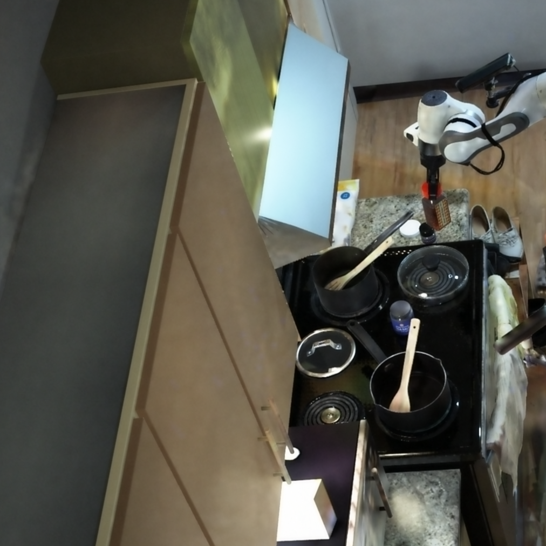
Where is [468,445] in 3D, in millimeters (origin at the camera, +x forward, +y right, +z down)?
(3895, 510, 453)

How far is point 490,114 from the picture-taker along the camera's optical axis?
6.074m

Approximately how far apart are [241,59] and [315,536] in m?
1.134

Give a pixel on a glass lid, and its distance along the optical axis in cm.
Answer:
(431, 262), 424.4 cm

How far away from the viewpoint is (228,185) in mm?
3089

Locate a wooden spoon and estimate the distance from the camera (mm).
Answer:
(403, 396), 3986 mm

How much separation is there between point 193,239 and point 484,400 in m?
1.463

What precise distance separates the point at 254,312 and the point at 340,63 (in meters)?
0.895

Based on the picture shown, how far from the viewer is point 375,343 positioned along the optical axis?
4.082 m

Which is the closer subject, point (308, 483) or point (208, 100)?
point (208, 100)

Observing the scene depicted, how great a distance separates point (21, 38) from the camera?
2945 mm

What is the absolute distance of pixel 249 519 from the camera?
3007mm

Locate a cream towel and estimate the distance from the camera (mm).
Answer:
[507,435], 4024 mm

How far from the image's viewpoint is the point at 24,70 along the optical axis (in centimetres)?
294.6

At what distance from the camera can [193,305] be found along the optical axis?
9.109 ft

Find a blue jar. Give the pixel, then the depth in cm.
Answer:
(401, 315), 414.7 cm

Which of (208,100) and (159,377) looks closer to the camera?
(159,377)

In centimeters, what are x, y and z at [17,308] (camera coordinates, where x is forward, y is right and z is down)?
(268.8, -46.1, 6.4)

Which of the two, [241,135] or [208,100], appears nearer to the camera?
[208,100]

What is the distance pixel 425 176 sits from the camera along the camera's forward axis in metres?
5.925

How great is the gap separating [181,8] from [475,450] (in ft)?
4.901

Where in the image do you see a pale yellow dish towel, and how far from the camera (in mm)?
(504, 298), 4288 mm
